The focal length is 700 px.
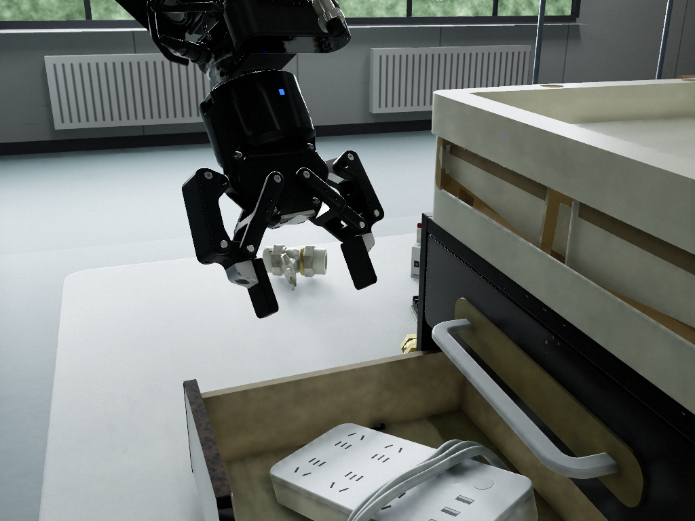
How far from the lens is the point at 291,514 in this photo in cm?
51.0

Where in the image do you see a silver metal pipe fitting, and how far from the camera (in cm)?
(303, 258), 94.9 cm

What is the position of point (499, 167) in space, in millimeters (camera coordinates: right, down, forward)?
(99, -61, 458)

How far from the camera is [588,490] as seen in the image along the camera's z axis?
387 mm

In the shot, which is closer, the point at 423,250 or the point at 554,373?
the point at 554,373

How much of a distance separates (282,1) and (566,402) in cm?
29.8

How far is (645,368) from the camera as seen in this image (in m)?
0.33

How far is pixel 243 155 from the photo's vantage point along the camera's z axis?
1.591 ft

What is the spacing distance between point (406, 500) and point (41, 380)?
1972mm

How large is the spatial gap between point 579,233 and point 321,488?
24.3 centimetres

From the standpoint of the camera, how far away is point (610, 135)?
516 mm

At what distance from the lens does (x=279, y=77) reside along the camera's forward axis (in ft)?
1.60

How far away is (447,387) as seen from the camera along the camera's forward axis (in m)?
0.62

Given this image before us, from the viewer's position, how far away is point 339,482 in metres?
0.48

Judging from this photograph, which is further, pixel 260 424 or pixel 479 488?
pixel 260 424

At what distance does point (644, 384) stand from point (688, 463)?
1.54 inches

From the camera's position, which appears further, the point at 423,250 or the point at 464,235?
the point at 423,250

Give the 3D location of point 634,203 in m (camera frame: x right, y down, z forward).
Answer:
(0.131, -0.026, 0.319)
